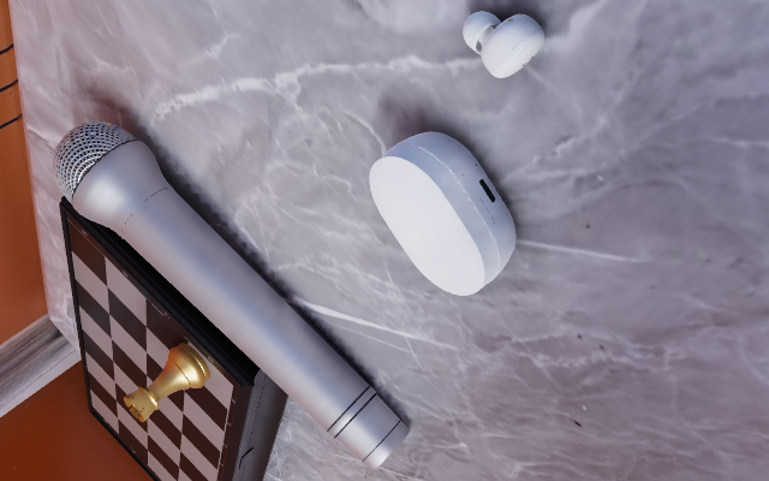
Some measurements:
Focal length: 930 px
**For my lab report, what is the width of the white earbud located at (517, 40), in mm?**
18 millimeters

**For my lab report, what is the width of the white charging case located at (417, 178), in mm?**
58 millimeters

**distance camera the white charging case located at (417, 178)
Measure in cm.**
31.4 centimeters

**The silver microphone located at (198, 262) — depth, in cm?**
47.8 centimeters

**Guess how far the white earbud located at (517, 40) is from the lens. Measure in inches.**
10.5 inches

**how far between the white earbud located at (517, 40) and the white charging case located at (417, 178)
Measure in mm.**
66 millimeters

